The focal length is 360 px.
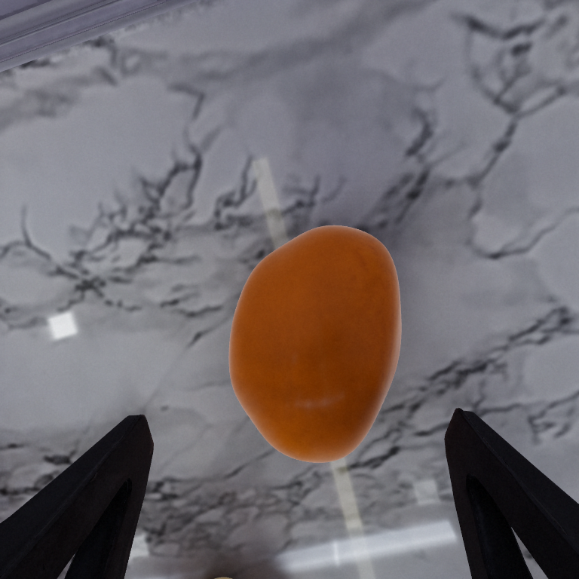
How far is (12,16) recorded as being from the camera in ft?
0.580

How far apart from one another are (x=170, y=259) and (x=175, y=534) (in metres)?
0.140

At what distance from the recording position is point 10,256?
7.01 inches

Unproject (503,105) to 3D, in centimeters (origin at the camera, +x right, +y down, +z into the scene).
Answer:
(9.1, -7.8, 15.2)

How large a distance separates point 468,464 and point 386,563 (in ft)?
0.413

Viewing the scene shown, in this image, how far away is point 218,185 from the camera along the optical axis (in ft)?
0.544

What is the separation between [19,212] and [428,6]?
209mm

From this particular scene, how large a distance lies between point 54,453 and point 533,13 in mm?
300

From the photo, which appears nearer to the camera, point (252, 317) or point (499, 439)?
point (499, 439)

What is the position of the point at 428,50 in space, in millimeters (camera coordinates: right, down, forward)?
(59, -102, 153)

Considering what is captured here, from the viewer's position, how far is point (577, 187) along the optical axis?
0.152m

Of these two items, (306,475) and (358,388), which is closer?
(358,388)

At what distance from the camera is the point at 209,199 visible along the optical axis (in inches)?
6.56

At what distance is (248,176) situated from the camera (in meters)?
0.164

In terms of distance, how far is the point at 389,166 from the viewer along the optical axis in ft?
0.519

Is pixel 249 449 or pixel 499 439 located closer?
pixel 499 439

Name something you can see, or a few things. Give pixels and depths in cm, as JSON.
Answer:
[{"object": "orange fruit", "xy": [289, 368], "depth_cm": 9.6}]

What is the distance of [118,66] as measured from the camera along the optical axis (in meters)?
0.165
